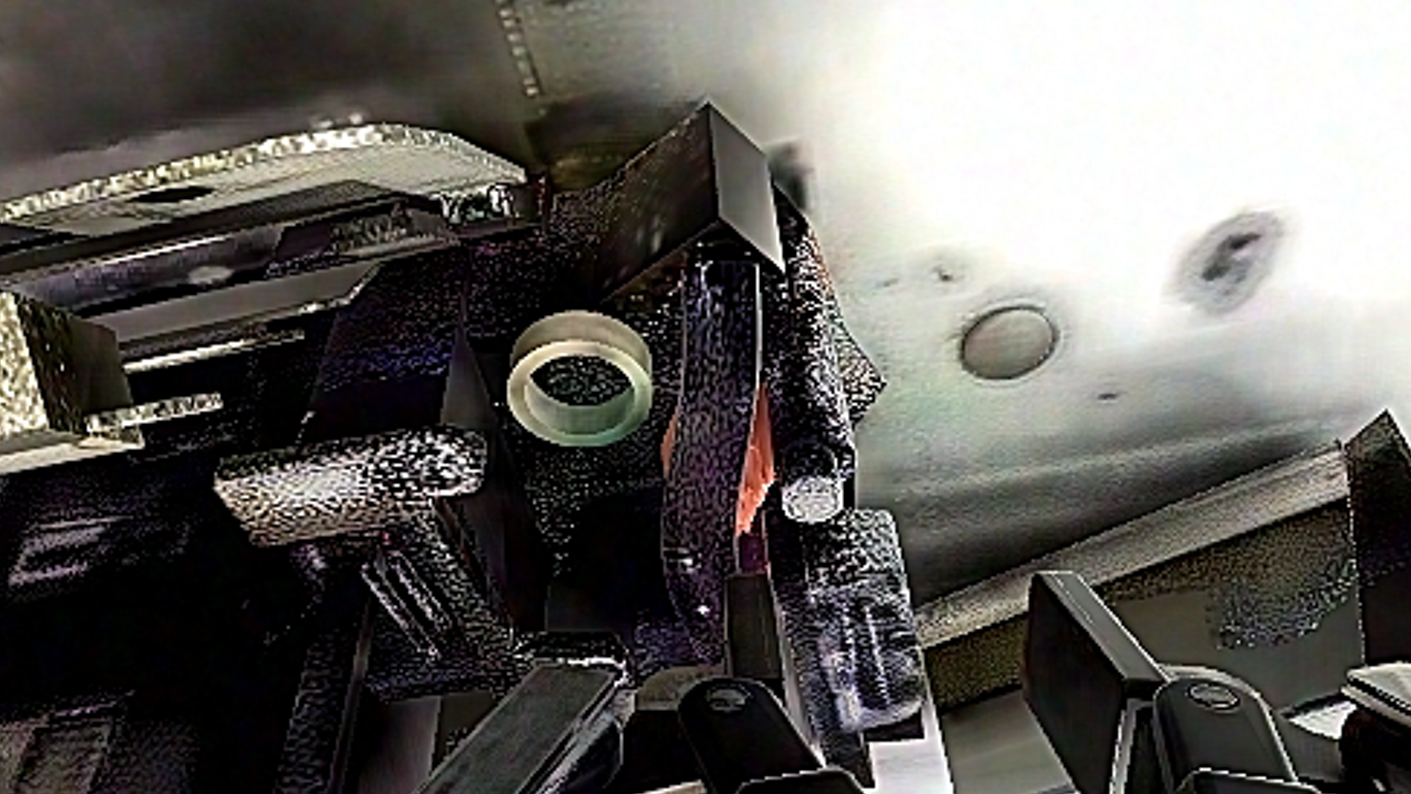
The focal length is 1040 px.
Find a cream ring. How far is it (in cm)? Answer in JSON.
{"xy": [615, 415], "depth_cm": 24.4}
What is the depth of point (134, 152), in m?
0.253
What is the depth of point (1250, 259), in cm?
28.7
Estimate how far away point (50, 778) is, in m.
0.200
